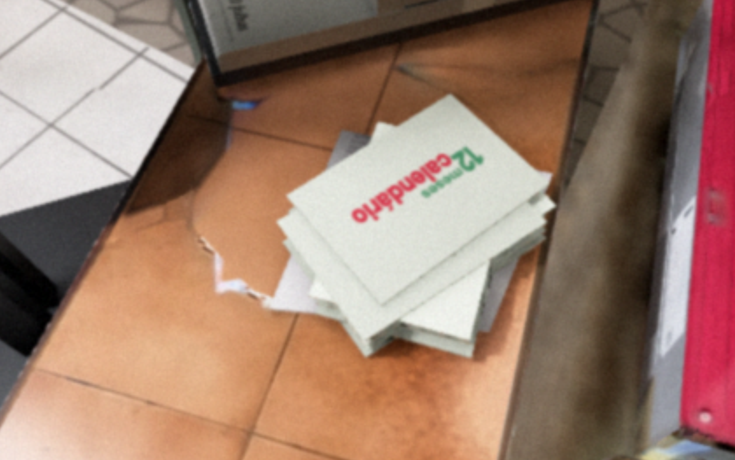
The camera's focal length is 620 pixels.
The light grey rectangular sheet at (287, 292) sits 565 mm from the camera.
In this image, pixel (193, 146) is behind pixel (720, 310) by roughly 128 mm.
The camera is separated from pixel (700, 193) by 614 mm.
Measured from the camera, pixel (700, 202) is 607 mm away.
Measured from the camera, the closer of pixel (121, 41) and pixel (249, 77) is pixel (249, 77).
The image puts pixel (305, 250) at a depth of 545 mm.
